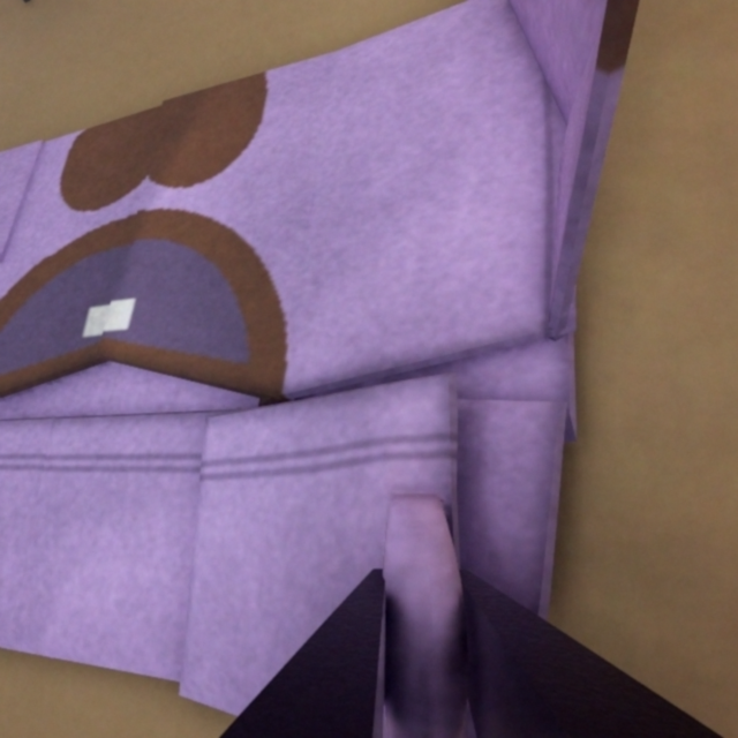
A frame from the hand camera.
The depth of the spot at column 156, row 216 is 0.196 metres.
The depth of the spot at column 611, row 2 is 0.064 metres.
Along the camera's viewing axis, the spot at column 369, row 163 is 0.163 metres out.
